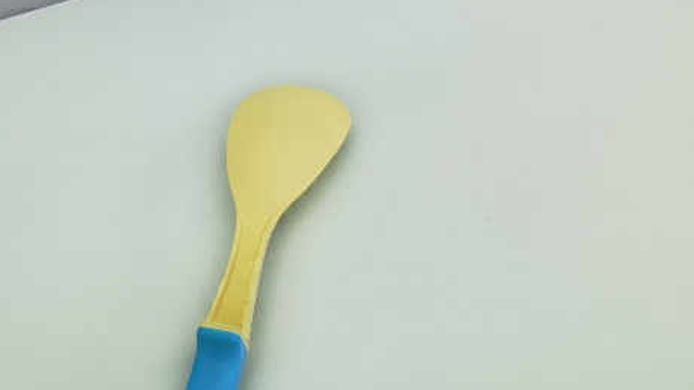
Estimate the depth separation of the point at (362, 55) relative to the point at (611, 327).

around 57 millimeters

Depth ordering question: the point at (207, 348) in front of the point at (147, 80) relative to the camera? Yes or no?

yes

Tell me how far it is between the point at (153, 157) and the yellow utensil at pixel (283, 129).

around 50 millimeters

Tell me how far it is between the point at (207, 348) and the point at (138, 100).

around 109 millimeters

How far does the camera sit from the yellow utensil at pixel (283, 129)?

around 288 millimeters

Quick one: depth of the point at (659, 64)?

around 310 millimeters

